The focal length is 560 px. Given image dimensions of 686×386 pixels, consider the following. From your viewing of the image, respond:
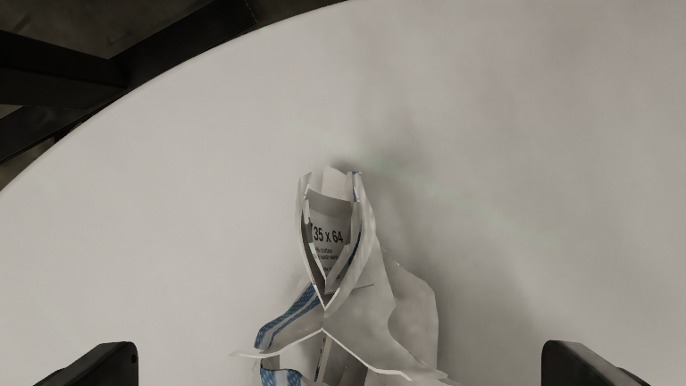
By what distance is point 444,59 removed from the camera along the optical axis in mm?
295

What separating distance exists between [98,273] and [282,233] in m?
0.107

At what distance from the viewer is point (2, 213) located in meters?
0.309

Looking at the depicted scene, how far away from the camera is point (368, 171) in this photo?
303 mm

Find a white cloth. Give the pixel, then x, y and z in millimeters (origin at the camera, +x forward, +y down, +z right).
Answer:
(339, 226), at (243, 15, -1)

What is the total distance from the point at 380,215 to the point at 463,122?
6.7 cm

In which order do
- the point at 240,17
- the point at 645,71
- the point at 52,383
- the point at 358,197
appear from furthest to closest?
the point at 240,17 > the point at 645,71 > the point at 358,197 > the point at 52,383

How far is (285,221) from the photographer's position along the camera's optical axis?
30.7 centimetres

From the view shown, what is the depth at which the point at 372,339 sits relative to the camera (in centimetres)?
21.2

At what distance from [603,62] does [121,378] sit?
28.0 centimetres

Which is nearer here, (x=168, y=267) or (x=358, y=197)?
(x=358, y=197)

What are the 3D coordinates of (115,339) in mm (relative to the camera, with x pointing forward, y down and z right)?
(316, 83, -130)

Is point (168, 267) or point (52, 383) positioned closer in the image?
point (52, 383)

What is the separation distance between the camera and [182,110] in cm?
30.1

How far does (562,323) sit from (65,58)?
718mm

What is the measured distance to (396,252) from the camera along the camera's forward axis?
308mm

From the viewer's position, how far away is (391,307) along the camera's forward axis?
0.838 feet

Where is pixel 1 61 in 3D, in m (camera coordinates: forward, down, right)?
(0.600, -0.142, -0.369)
